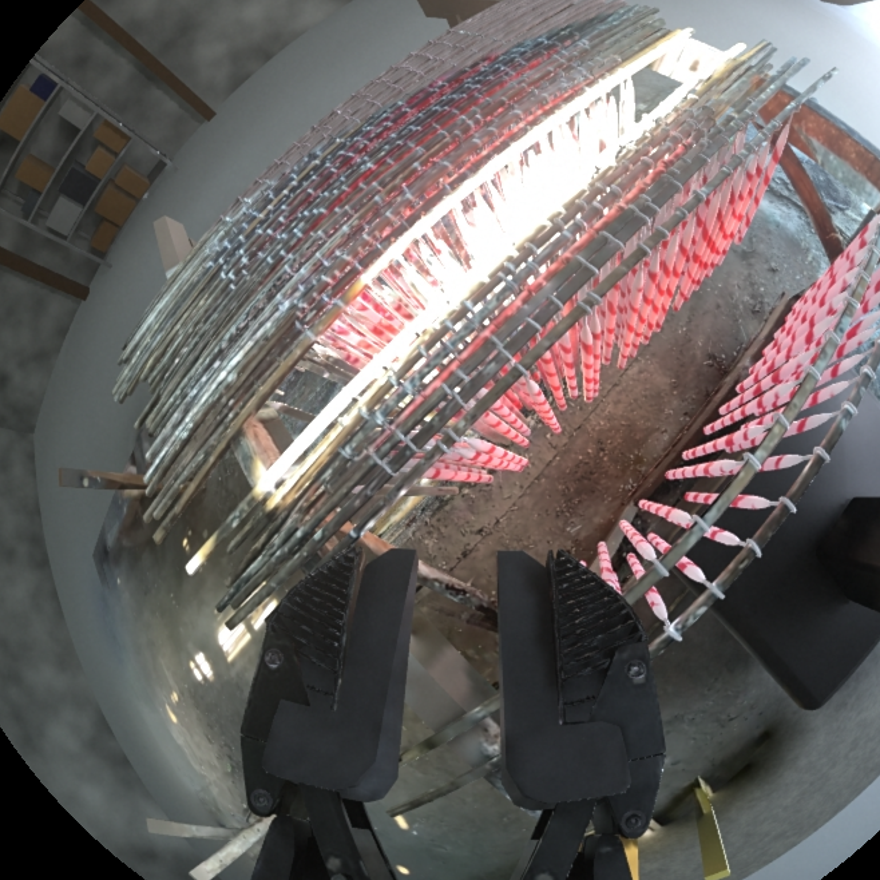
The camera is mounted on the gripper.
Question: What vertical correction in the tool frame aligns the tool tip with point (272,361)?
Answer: Down: 2.1 centimetres.

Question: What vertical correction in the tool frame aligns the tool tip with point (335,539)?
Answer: Down: 15.5 centimetres.

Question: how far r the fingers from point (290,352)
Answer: 31.3 centimetres.

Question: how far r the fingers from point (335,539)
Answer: 24.7 centimetres.

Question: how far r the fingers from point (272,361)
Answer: 32.6 centimetres.

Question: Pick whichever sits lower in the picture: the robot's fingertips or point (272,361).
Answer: The robot's fingertips.

